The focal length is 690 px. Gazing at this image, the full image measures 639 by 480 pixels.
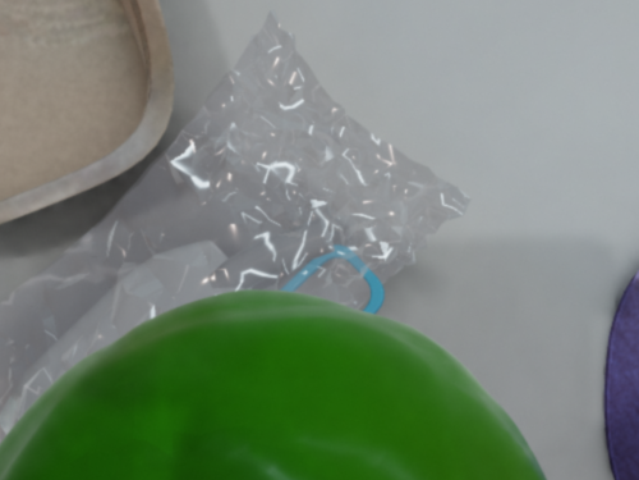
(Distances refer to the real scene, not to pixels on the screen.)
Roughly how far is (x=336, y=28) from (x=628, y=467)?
17.6 centimetres

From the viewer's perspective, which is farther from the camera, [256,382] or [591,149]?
[591,149]

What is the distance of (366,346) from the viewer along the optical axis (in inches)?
3.17

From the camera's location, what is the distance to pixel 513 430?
87 millimetres

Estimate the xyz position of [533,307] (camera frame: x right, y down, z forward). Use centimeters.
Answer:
(7.2, 2.3, 23.0)

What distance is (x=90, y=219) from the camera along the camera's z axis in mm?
240

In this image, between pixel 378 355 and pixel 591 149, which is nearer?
pixel 378 355

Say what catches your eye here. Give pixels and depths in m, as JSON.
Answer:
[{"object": "curved blue strip", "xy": [372, 305], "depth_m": 0.202}]

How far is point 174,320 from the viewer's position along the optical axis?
3.47 inches

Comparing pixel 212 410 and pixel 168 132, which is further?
pixel 168 132

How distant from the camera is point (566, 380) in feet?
0.74

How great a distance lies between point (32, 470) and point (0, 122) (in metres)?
0.20

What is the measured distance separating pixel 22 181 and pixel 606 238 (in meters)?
0.20

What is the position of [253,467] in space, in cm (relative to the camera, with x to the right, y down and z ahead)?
(-0.6, 2.2, 6.5)

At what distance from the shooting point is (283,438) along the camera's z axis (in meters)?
0.07

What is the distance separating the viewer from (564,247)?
23.2cm

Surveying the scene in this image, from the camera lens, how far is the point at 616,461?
220mm

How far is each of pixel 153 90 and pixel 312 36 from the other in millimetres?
72
